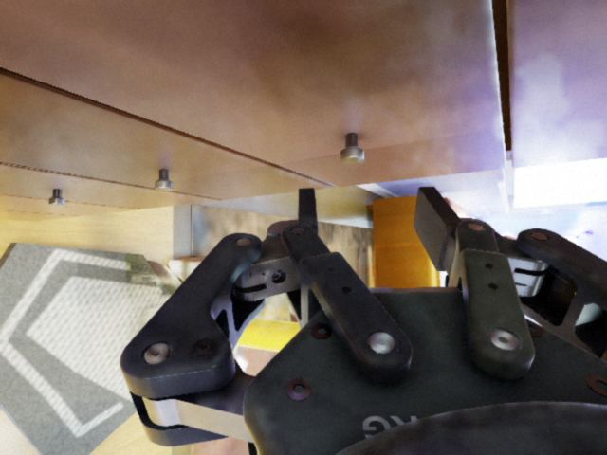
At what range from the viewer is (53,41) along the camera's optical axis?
0.423ft

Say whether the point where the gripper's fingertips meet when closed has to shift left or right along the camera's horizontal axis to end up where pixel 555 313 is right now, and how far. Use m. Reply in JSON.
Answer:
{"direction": "right", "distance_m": 0.055}

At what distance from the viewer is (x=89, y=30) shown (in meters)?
0.123

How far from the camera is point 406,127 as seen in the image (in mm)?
225

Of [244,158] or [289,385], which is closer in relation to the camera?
[289,385]

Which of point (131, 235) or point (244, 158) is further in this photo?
point (131, 235)

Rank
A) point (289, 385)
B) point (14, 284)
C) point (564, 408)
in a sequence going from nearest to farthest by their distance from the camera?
1. point (564, 408)
2. point (289, 385)
3. point (14, 284)

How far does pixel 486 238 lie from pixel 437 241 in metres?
0.024

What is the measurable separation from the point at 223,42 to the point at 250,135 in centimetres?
10.4

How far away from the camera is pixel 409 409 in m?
0.071

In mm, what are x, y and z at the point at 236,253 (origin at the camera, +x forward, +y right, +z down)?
(114, -21, 8)

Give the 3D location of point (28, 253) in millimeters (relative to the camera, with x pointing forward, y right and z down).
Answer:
(820, -612, 58)

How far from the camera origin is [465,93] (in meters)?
0.178

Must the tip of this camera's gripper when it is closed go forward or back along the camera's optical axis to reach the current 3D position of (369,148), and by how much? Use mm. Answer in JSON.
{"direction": "forward", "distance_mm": 97}

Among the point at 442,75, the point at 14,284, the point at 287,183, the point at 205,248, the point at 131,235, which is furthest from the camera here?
the point at 205,248

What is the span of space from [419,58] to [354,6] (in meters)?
0.043

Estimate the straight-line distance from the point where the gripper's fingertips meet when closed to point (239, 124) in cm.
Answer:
9.3

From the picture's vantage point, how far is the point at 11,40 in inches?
5.04

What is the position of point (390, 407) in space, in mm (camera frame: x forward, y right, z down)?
(71, 17, 35)

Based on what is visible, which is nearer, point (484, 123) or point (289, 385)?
point (289, 385)

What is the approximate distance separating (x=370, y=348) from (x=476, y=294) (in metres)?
0.033

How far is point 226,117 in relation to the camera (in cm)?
20.3

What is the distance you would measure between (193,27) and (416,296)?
0.365ft

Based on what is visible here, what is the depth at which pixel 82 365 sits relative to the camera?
2.944 feet

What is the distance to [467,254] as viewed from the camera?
104mm

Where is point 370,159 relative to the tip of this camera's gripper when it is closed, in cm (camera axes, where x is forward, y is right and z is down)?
(13.0, 2.7, -4.5)

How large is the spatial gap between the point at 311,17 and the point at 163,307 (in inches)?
3.90
